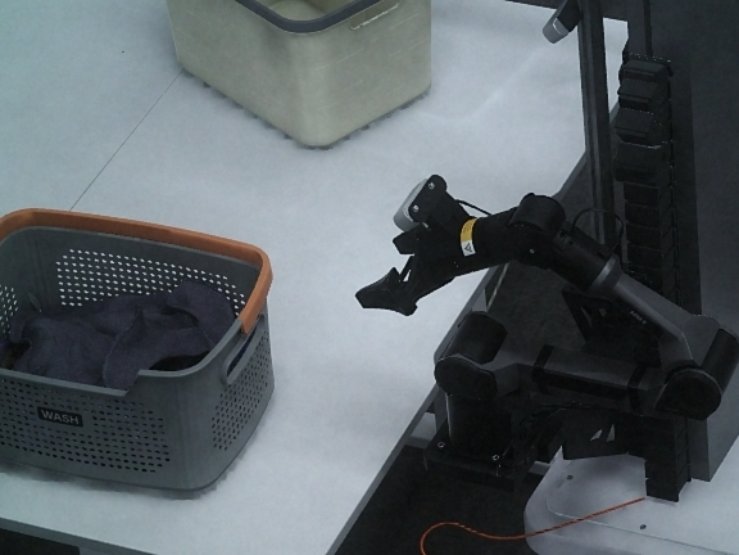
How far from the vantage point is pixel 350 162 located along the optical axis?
489.5 centimetres

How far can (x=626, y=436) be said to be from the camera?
4600 mm

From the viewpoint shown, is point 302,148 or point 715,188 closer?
point 715,188

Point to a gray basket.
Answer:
[14, 247]

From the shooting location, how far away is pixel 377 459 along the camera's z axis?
4411 mm

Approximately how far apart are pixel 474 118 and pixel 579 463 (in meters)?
0.569

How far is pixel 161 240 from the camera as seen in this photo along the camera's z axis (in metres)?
4.493

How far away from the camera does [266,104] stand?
494.8cm

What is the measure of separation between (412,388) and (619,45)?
0.769 metres

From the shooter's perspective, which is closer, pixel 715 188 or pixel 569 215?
pixel 715 188

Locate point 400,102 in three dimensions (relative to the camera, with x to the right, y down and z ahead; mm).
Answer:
(42, -235, 4973)

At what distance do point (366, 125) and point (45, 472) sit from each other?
771 millimetres

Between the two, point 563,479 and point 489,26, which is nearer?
point 563,479

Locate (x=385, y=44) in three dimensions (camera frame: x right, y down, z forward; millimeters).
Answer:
(21, -307, 4888)

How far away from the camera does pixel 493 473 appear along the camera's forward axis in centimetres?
431.0

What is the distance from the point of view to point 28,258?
4565 mm

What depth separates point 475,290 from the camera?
4.657 metres

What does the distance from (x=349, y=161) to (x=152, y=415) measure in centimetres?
70.6
